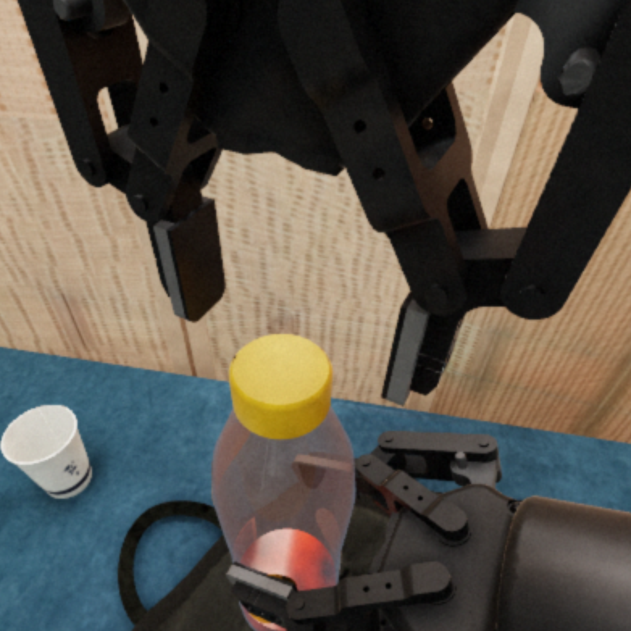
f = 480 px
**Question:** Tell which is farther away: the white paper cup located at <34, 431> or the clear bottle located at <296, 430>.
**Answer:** white paper cup

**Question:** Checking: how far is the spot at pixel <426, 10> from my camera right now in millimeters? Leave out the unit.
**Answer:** 82

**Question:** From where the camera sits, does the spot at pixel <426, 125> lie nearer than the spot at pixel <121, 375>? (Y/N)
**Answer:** Y

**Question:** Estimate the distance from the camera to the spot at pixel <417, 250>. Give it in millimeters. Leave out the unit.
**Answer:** 106

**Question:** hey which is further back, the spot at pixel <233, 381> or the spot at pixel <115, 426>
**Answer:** spot at pixel <115, 426>

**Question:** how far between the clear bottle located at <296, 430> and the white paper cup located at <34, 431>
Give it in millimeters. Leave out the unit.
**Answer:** 465

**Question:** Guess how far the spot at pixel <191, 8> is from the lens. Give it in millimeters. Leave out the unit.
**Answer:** 91

